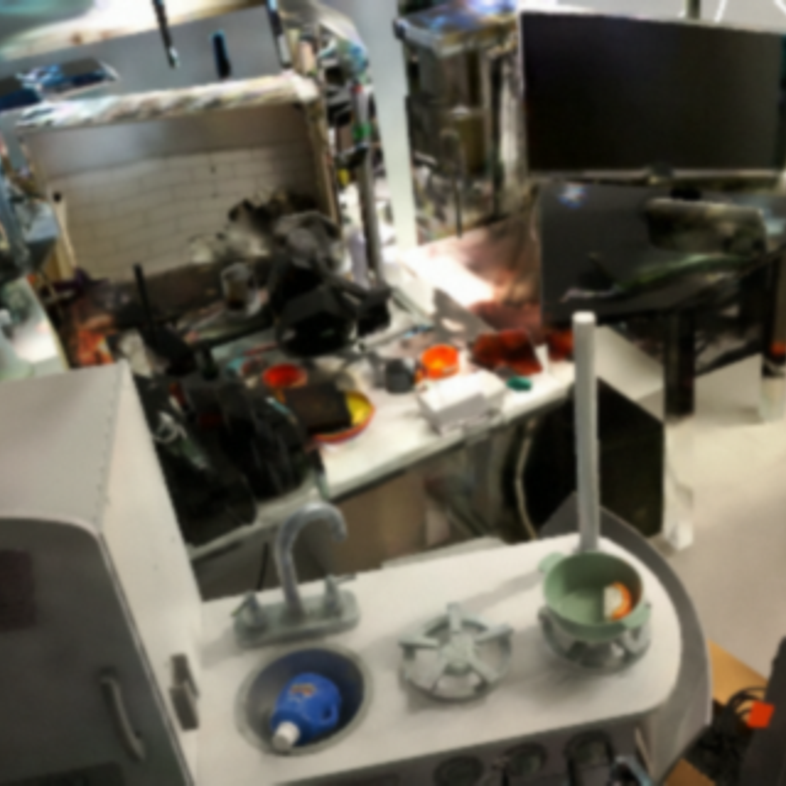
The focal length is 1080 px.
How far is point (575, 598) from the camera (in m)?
1.314
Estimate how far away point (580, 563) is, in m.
1.321
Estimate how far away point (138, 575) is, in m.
1.072
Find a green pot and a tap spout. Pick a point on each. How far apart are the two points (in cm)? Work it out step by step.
Green pot: at (585, 593), depth ≈ 132.0 cm
Tap spout: at (337, 534), depth ≈ 134.3 cm
Difference in the image plane ≈ 31.3 cm
Depth difference = 134.3 - 132.0 = 2.3 cm
Total distance = √(difference in the image plane² + depth difference²) = √(31.3² + 2.3²) = 31.4 cm
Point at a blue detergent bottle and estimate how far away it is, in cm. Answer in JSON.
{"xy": [298, 706], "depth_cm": 123.6}
